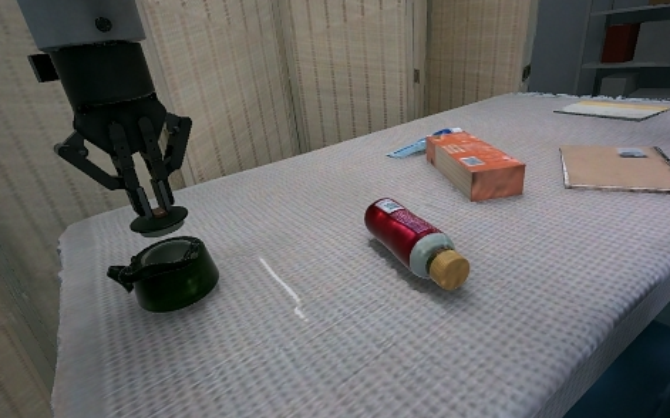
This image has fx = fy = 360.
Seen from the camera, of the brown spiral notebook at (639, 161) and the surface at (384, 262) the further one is the brown spiral notebook at (639, 161).
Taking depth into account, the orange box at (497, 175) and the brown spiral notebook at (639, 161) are 28.3 cm apart.
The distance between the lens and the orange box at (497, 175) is 56.1 cm.
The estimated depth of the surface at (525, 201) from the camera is 56.0 cm.
